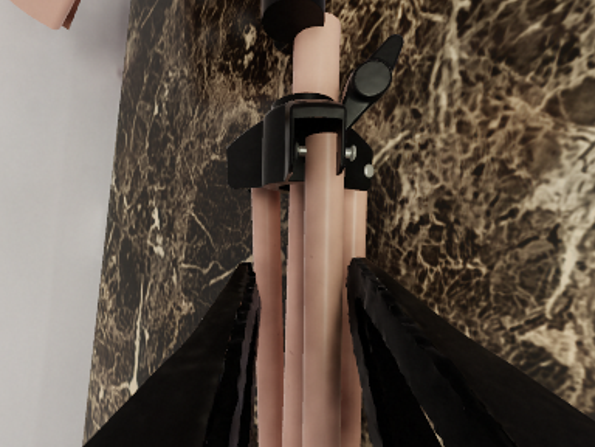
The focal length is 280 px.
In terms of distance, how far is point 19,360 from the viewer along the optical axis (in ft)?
0.856

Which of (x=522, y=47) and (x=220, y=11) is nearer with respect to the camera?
(x=522, y=47)

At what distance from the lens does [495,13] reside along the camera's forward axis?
0.394 ft

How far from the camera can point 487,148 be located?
4.73 inches

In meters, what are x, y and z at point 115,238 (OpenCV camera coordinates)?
(-0.190, 0.015, 0.267)

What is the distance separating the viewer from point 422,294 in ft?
0.427

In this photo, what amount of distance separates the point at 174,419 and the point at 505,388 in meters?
0.047

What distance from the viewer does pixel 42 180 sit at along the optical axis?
0.253 metres

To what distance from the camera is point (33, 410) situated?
0.915ft

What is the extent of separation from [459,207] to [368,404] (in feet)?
0.288

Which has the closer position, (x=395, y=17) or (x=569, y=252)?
(x=569, y=252)

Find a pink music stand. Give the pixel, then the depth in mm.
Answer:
(321, 151), 86 mm

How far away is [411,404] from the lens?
72 mm

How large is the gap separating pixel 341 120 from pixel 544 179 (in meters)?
0.084

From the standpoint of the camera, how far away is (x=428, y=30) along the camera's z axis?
0.432 ft

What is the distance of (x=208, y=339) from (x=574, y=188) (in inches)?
5.16

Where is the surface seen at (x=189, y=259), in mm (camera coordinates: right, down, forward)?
(-86, 29, 209)
